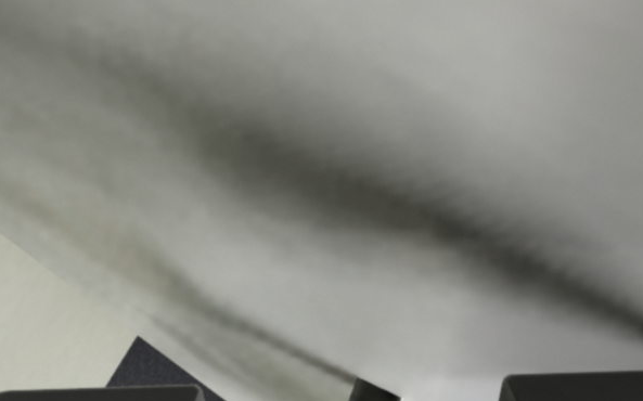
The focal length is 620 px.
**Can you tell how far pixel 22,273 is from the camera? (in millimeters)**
Roughly 1238 mm.

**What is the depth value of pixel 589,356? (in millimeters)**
Roughly 64 mm.

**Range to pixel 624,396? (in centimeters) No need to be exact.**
Roughly 5 cm.

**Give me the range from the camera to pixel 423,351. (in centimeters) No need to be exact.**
Roughly 9 cm.

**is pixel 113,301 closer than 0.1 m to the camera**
No.

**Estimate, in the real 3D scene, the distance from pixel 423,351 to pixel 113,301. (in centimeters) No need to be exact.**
Roughly 18 cm.

